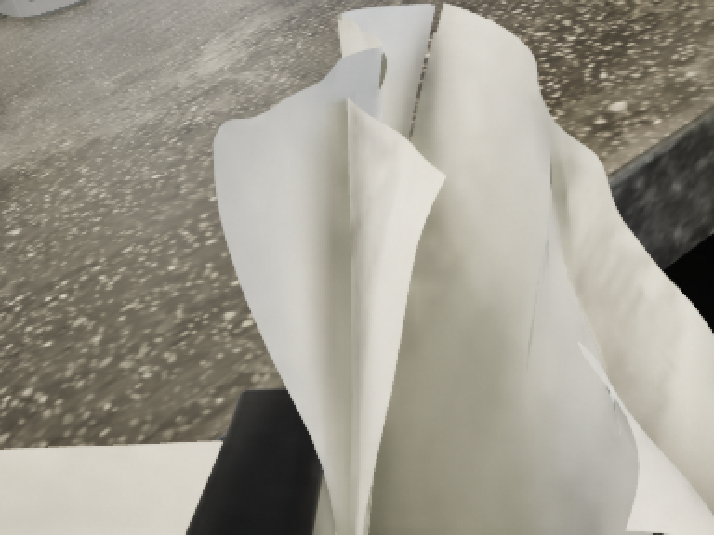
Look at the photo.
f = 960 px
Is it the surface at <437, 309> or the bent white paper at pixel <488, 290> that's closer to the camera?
bent white paper at pixel <488, 290>

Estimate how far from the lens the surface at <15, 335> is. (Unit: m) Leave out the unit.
0.230

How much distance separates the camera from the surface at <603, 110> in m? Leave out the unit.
0.249

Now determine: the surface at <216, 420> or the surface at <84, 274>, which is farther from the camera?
surface at <84, 274>

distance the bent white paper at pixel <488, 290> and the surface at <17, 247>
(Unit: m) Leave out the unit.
0.198

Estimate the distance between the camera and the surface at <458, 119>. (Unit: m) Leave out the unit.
0.132

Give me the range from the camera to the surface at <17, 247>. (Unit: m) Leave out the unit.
0.274

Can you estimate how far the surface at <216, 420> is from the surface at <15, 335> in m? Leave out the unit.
0.075

